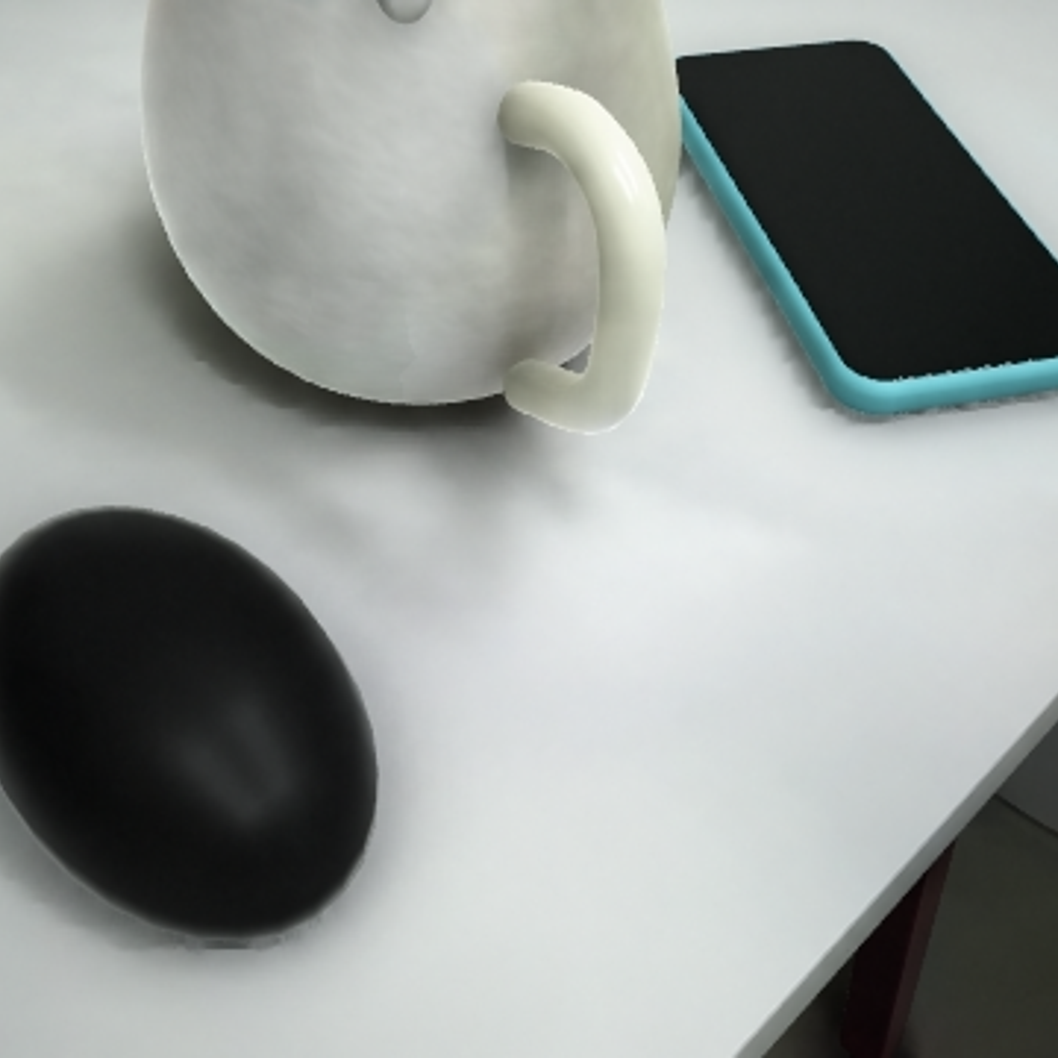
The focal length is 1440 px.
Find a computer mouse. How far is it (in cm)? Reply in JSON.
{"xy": [127, 721], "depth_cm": 22.5}
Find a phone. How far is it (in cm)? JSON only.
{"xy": [844, 210], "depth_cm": 35.7}
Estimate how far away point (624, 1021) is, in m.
0.226
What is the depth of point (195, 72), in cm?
26.2
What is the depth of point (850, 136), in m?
0.379
